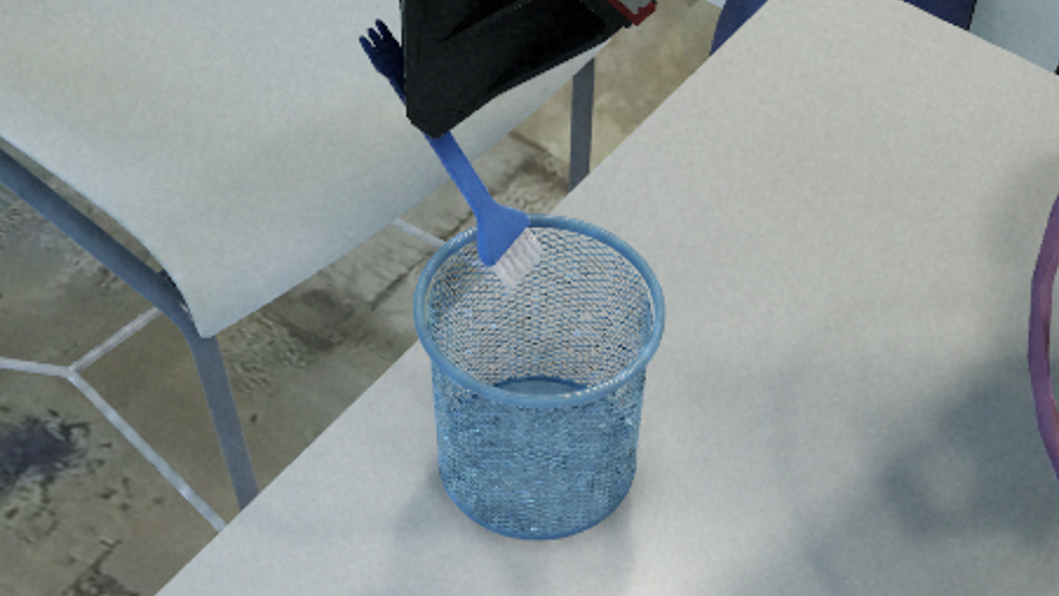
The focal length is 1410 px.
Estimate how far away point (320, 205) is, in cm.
110.1
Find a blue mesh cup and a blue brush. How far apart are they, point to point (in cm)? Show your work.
Blue mesh cup: at (491, 500), depth: about 56.4 cm
Blue brush: at (508, 266), depth: about 49.7 cm
Difference in the image plane: about 8.5 cm
Depth difference = 56.4 - 49.7 = 6.7 cm
Total distance = sqrt(difference in the image plane^2 + depth difference^2) = sqrt(8.5^2 + 6.7^2) = 10.8 cm
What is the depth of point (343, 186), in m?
1.115
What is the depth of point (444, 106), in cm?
43.7
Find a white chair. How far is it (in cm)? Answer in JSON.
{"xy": [247, 141], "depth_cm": 110.7}
